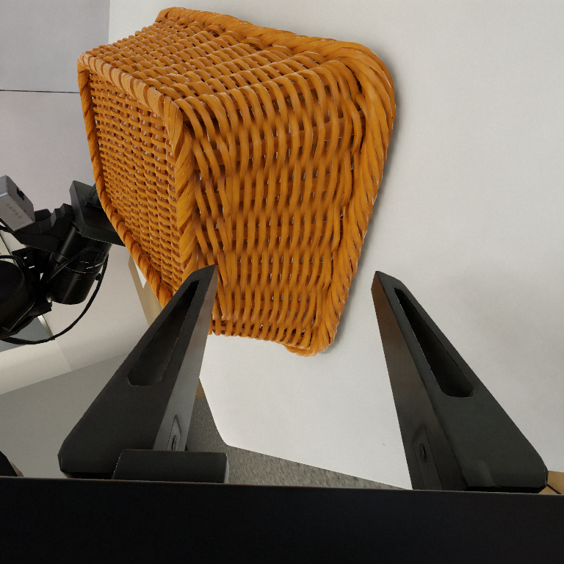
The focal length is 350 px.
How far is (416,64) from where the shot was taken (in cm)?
15.0

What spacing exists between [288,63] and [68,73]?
55.4 centimetres

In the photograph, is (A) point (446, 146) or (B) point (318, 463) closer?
(A) point (446, 146)

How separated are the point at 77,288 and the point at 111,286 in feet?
5.102

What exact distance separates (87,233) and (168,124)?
0.285m

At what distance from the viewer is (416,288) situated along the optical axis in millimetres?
177

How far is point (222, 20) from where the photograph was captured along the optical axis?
9.11 inches

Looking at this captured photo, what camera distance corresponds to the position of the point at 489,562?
45 millimetres

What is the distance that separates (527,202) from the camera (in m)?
0.129

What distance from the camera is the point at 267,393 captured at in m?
0.355

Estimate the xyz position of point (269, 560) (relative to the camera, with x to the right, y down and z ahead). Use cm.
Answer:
(-0.2, 3.5, 4.4)

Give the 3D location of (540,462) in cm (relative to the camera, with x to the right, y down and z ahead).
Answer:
(4.8, 3.4, 6.6)

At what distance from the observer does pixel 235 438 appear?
475mm

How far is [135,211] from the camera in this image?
0.281m

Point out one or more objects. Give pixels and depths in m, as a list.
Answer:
- orange brown basket (186,238): 0.167 m

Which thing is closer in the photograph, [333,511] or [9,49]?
[333,511]

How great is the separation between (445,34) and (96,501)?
178 mm

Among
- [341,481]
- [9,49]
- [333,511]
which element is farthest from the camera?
[341,481]
